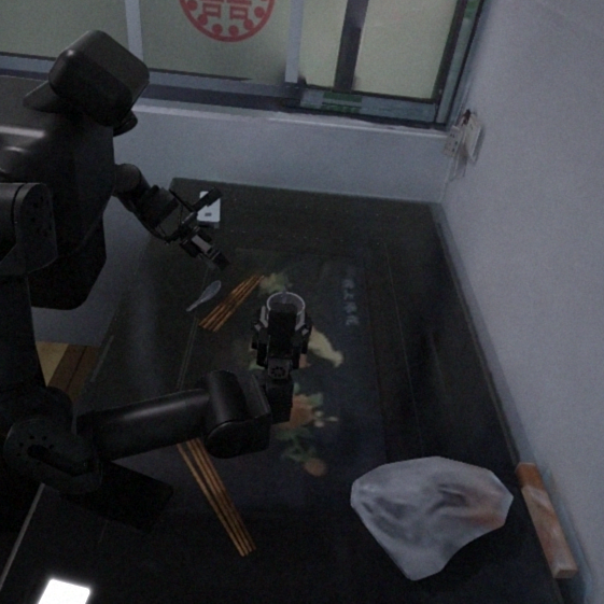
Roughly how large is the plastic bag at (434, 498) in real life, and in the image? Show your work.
True size ~ 22.3 cm
Opposite edges: (378, 540), (478, 467)
Apparent size = sqrt((478 - 378)**2 + (540 - 467)**2) = 124 px
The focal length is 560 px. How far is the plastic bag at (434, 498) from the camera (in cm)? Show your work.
Depth = focal length * true size / apparent size = 560 * 22.3 / 124 = 100.7 cm
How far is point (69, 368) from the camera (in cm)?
221.5
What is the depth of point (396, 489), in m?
0.960
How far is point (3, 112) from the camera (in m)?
0.818
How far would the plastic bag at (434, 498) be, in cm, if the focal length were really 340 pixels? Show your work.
Depth = focal length * true size / apparent size = 340 * 22.3 / 124 = 61.1 cm
